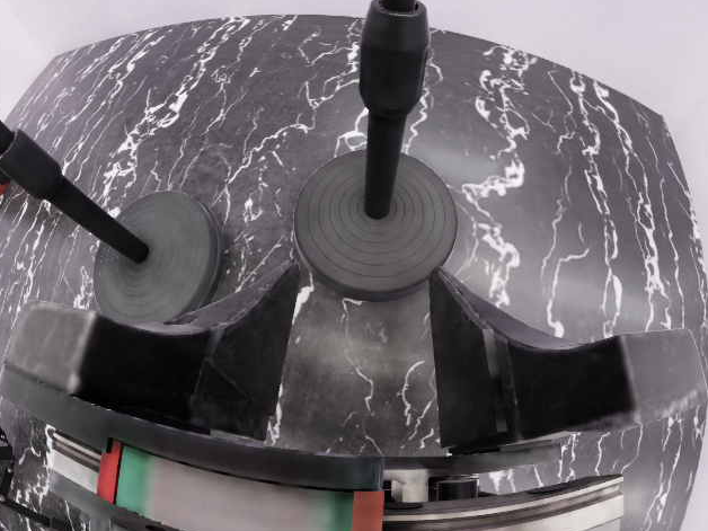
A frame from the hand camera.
Q: Does the black round base stand at (x=389, y=246) fall at a range of less than 11 centimetres from the camera? (yes/no)
A: no
Q: So how far away from us is point (x=527, y=266) in this picture, in cm? A rough figure will do.
A: ~21 centimetres
Q: Work out whether point (x=398, y=106) or point (x=308, y=338) is the more distant one.
A: point (x=308, y=338)
Q: depth check: point (x=487, y=357) vs point (x=313, y=307), which is farther
A: point (x=313, y=307)
Q: How far is point (x=187, y=250) from me, looking through this camera, in cm? A rough figure will do.
A: ~20 centimetres
